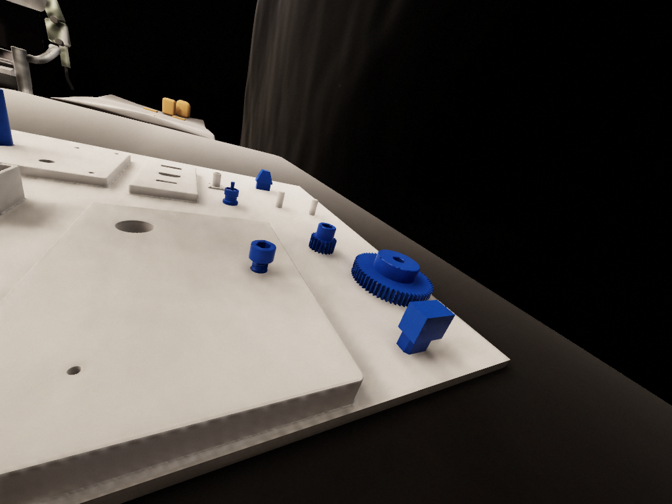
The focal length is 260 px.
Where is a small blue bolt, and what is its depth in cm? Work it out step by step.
Pixel: (263, 250)
Endpoints: (258, 273), (264, 240)
Apparent span = sqrt((264 - 258)^2 + (273 - 240)^2) = 34 px
Actual span: about 1.8 cm
Distance from the camera = focal length * actual span / apparent span = 260 * 1.8 / 34 = 13.8 cm
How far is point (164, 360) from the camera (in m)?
0.076
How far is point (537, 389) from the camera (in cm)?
14.5
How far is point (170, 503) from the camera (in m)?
0.064
